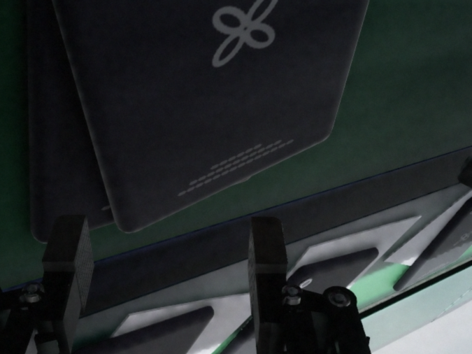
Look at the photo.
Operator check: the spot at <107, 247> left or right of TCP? left
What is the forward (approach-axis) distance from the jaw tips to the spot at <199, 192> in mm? approximately 110 mm
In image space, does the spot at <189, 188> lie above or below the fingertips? above
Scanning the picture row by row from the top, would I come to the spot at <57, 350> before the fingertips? no
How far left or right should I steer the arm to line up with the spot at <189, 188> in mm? right by 3 mm
